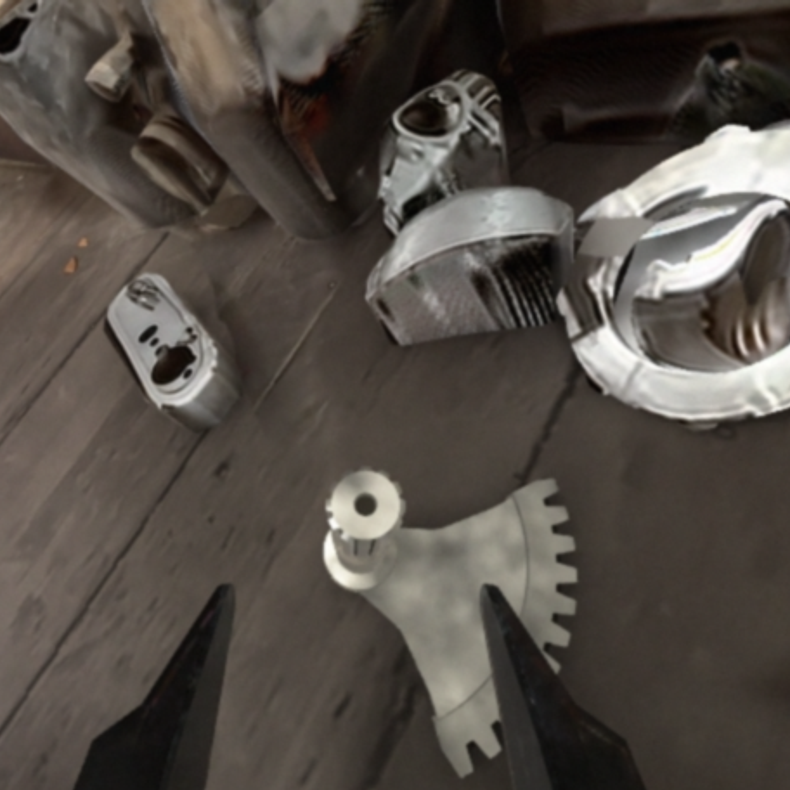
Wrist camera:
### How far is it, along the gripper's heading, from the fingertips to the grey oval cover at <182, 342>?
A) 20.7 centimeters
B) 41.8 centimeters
A) 20.7 centimeters

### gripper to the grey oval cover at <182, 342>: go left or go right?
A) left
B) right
A) left

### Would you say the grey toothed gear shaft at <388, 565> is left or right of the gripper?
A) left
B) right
B) right

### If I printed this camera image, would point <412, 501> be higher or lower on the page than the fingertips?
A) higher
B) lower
A) higher

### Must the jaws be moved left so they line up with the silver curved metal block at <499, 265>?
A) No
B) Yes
A) No

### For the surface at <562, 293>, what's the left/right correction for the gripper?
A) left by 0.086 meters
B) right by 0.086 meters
B) right by 0.086 meters

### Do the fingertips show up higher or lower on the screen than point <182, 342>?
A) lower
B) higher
A) lower

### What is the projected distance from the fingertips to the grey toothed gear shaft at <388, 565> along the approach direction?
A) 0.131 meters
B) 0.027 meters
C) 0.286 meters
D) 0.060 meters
D) 0.060 meters

